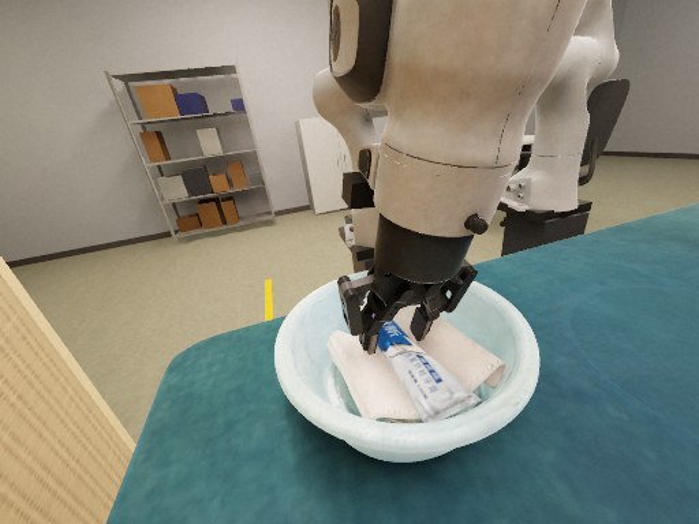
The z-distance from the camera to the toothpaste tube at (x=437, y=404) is 23.9 cm.
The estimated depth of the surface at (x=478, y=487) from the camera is 23.4 cm.
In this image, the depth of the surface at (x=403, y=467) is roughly 25.4 cm.
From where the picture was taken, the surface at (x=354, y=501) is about 23.5 cm away.
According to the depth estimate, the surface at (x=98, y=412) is 84.3 cm from the camera.
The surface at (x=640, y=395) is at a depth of 28.8 cm.
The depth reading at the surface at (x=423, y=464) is 25.4 cm.
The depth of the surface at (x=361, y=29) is 16.4 cm.
